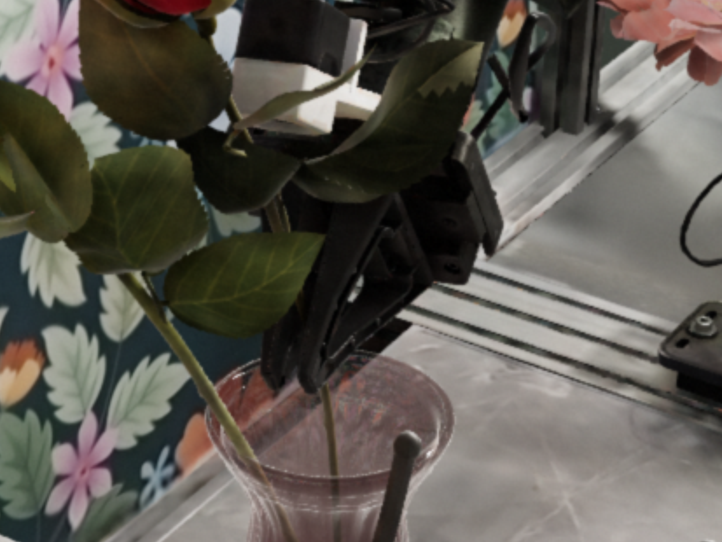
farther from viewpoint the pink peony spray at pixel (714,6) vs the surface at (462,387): The surface at (462,387).
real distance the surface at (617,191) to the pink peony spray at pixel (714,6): 0.9 m.
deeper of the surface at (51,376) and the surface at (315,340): The surface at (51,376).
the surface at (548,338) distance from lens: 1.4 m.
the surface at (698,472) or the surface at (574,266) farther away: The surface at (574,266).
